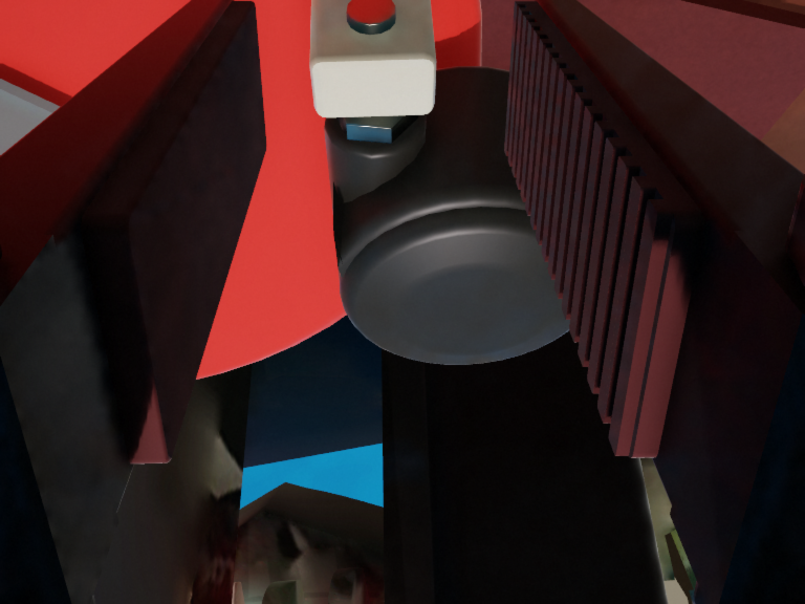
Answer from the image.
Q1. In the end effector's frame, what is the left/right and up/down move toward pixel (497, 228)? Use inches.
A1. right 0.7 in, down 1.1 in

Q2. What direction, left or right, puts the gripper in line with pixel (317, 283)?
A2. left

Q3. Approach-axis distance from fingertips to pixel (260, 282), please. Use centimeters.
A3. 7.8 cm

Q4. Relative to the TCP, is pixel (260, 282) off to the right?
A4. no

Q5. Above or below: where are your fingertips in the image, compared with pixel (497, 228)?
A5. above

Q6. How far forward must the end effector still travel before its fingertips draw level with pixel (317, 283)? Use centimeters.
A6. 7.9 cm

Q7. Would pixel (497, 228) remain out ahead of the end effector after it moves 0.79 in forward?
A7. no

